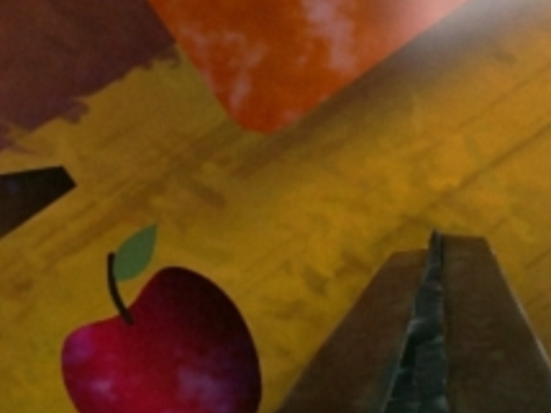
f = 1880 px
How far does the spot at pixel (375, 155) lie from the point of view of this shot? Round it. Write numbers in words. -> Sixteen centimetres.
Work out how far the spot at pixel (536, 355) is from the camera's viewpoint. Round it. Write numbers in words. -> Eleven centimetres.
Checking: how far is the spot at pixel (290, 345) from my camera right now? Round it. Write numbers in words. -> Sixteen centimetres.
